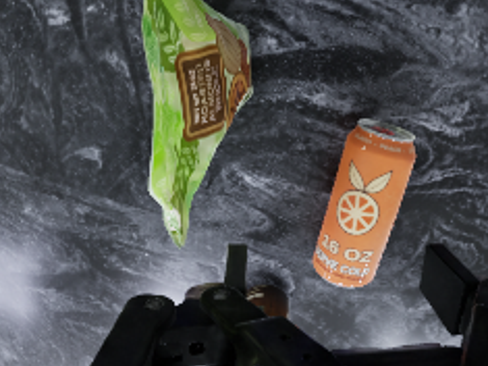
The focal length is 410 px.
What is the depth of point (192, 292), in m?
0.129
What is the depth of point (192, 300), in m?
0.122
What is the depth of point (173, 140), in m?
0.246
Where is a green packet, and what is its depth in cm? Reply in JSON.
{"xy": [200, 73], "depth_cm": 25.9}
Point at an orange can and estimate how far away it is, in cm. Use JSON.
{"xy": [374, 186], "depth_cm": 34.4}
